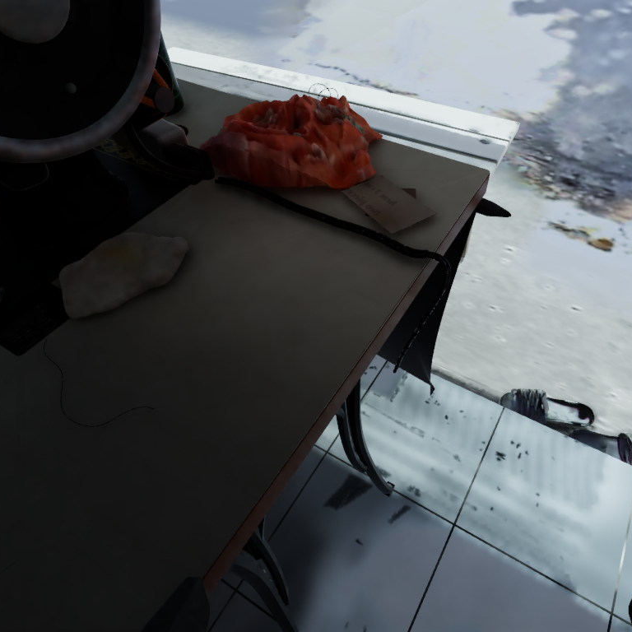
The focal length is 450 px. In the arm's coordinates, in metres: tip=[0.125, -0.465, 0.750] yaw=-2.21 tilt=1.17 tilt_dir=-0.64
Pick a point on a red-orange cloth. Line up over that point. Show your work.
Red-orange cloth: pixel (328, 125)
Going straight down, the gripper lands: below the picture
Offset right in the picture ≈ -0.047 m
Offset up in the picture ≈ 0.324 m
Picture right, in the arm's axes = (cos(yaw), sin(yaw)) = (cos(-2.21), sin(-2.21)) = (-0.597, -0.803)
Picture up, in the arm's axes = (-sin(yaw), cos(yaw)) = (0.803, -0.597)
Move = offset right × picture right + offset up × picture up = -0.047 × (-0.597, -0.803) + 0.324 × (0.803, -0.597) = (0.288, -0.156) m
Target = tip + move = (0.125, -0.465) + (0.288, -0.156) = (0.413, -0.621) m
Distance to move = √(0.288² + (-0.156)²) = 0.328 m
Already lined up (within 0.02 m)? 0.328 ≥ 0.02, so no
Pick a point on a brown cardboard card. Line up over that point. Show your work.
Brown cardboard card: pixel (383, 196)
Going straight down, the gripper lands: below the picture
Offset right in the picture ≈ -0.005 m
Offset up in the picture ≈ 0.254 m
Picture right, in the arm's axes = (cos(yaw), sin(yaw)) = (cos(-2.21), sin(-2.21)) = (-0.597, -0.803)
Picture up, in the arm's axes = (-sin(yaw), cos(yaw)) = (0.803, -0.597)
Move = offset right × picture right + offset up × picture up = -0.005 × (-0.597, -0.803) + 0.254 × (0.803, -0.597) = (0.207, -0.148) m
Target = tip + move = (0.125, -0.465) + (0.207, -0.148) = (0.332, -0.613) m
Distance to move = √(0.207² + (-0.148)²) = 0.254 m
Already lined up (within 0.02 m)? 0.254 ≥ 0.02, so no
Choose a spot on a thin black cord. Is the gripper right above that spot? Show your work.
Thin black cord: pixel (293, 208)
Going straight down, the gripper lands: below the picture
Offset right in the picture ≈ -0.068 m
Offset up in the picture ≈ 0.239 m
Picture right, in the arm's axes = (cos(yaw), sin(yaw)) = (cos(-2.21), sin(-2.21)) = (-0.597, -0.803)
Picture up, in the arm's axes = (-sin(yaw), cos(yaw)) = (0.803, -0.597)
Move = offset right × picture right + offset up × picture up = -0.068 × (-0.597, -0.803) + 0.239 × (0.803, -0.597) = (0.233, -0.088) m
Target = tip + move = (0.125, -0.465) + (0.233, -0.088) = (0.358, -0.553) m
Distance to move = √(0.233² + (-0.088)²) = 0.249 m
Lined up (within 0.02 m)? 0.249 ≥ 0.02, so no
